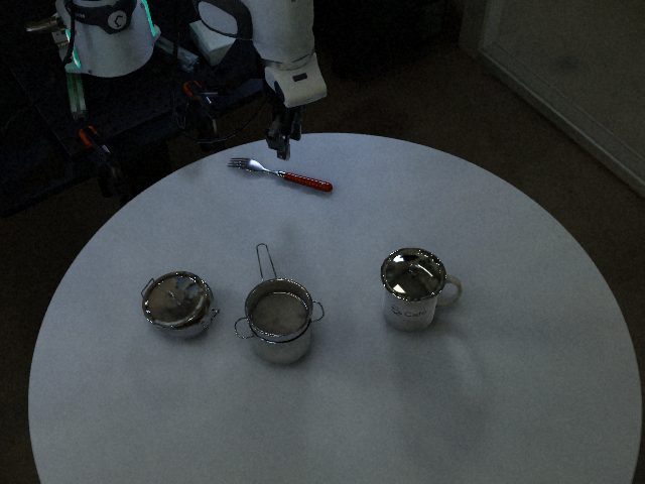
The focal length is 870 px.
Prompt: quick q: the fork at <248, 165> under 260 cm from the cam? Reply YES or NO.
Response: YES.

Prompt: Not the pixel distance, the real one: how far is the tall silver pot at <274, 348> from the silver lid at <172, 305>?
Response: Approx. 17 cm.

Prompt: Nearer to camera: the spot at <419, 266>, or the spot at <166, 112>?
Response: The spot at <419, 266>.

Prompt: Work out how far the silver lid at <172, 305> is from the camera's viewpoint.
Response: Approx. 130 cm.

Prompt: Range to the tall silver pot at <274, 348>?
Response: Approx. 126 cm.

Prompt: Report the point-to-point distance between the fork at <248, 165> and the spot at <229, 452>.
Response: Approx. 53 cm.

